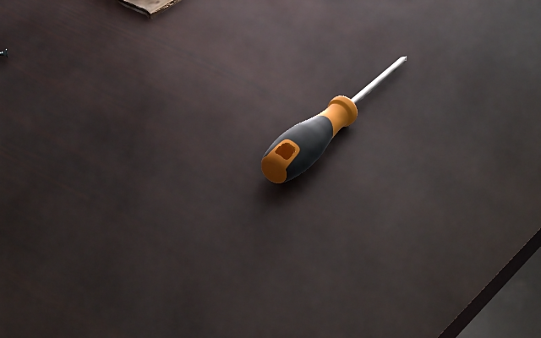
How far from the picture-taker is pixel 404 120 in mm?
1207

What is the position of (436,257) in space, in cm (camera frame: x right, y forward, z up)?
(12.9, 107.8, -6.8)

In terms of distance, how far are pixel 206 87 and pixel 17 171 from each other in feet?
0.629

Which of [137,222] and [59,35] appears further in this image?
[59,35]

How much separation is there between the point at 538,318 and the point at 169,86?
23.63 inches

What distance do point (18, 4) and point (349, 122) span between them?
0.365m

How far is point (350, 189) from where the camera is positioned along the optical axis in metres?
1.138

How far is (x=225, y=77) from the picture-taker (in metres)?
1.253

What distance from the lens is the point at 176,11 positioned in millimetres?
1333

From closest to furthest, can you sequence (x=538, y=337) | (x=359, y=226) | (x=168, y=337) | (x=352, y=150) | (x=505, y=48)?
(x=168, y=337)
(x=359, y=226)
(x=352, y=150)
(x=505, y=48)
(x=538, y=337)

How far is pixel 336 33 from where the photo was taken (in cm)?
130.6

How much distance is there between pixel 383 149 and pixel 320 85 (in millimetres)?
102

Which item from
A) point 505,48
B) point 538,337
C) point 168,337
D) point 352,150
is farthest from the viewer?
point 538,337

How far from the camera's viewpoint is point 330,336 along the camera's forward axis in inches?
39.95

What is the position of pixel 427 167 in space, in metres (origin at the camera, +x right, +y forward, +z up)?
(0.130, 1.159, 0.001)

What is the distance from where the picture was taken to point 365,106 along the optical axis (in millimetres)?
1221

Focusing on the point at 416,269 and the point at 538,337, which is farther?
the point at 538,337

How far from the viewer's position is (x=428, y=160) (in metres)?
1.166

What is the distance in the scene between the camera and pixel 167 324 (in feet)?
3.357

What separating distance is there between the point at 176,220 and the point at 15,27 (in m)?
0.315

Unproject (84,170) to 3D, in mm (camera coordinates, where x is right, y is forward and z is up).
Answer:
(-154, 1155, -1)

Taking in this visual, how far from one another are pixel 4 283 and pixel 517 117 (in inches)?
18.23

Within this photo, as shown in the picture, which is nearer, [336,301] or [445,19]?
[336,301]
